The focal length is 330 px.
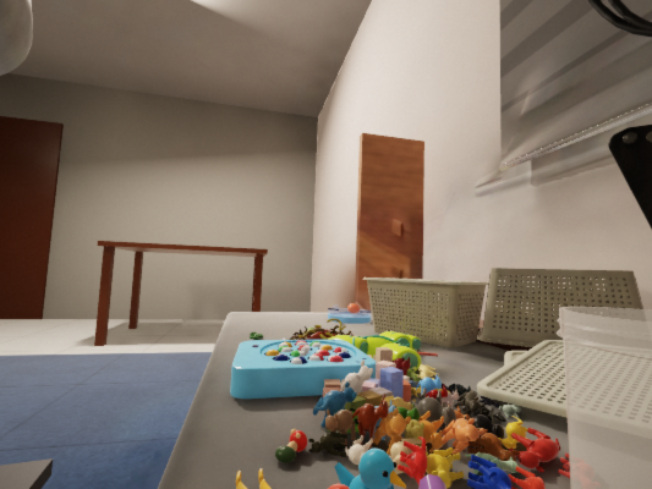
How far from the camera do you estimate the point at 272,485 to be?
0.750 ft

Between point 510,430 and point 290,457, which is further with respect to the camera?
point 510,430

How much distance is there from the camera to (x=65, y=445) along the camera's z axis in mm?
1043

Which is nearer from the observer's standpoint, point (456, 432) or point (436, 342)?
point (456, 432)

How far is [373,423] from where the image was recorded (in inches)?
11.12

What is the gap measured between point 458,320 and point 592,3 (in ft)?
1.849

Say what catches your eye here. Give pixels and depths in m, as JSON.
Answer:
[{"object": "open beige basket", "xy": [420, 298], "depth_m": 0.745}, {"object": "small toy animal", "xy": [535, 450], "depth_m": 0.266}]

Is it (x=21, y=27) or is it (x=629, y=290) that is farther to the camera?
(x=629, y=290)

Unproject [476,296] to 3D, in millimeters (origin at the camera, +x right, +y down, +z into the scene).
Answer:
(345, 117, 754)

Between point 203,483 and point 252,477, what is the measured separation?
33 millimetres

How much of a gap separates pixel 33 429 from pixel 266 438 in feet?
4.448

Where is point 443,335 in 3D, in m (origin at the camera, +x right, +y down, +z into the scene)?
(0.253, 0.194, 0.709)

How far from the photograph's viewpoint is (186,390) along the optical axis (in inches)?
60.97

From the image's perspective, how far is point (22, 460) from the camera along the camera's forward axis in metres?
0.958

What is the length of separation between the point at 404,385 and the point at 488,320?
32.6 centimetres

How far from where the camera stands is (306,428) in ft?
1.032

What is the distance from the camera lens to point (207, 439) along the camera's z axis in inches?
11.30

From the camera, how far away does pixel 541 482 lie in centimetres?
22.9
